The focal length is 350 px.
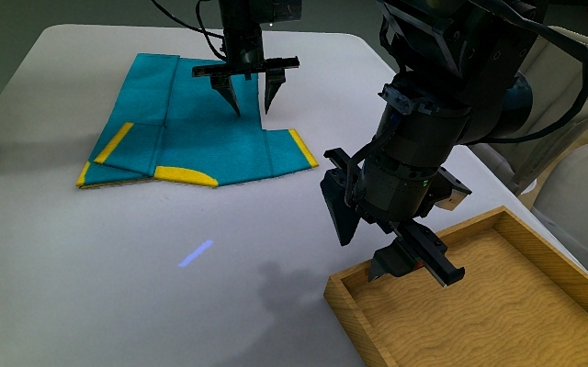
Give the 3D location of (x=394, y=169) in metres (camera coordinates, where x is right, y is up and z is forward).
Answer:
(0.076, 0.011, 0.268)

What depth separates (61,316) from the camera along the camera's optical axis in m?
0.340

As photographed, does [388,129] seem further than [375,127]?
No

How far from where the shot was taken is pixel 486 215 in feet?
1.516

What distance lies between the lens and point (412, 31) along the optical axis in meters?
0.220

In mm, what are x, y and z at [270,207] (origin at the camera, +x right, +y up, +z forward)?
(-32, -33, 479)

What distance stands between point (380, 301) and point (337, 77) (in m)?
0.558

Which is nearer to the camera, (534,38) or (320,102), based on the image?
(534,38)

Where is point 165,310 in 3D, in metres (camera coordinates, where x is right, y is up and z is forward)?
(-0.130, -0.129, 0.357)

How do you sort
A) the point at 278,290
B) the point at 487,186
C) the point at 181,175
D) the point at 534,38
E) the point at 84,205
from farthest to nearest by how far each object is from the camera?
1. the point at 487,186
2. the point at 181,175
3. the point at 84,205
4. the point at 278,290
5. the point at 534,38

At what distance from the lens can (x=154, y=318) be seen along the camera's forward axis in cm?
34.9

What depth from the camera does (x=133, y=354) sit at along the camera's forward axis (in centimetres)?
32.3

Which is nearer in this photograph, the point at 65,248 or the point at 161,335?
the point at 161,335

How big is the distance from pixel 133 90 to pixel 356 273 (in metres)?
0.519

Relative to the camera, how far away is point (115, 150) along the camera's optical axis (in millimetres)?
506

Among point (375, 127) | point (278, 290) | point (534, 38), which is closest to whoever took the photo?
point (534, 38)

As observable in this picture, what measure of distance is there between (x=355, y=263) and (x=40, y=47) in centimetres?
78.2

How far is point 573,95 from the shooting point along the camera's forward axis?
689mm

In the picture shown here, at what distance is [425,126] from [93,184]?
0.422m

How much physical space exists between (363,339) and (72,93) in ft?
2.059

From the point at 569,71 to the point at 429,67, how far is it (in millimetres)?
673

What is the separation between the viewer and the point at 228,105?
64.8cm

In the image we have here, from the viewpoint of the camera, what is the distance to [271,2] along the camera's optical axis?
479mm
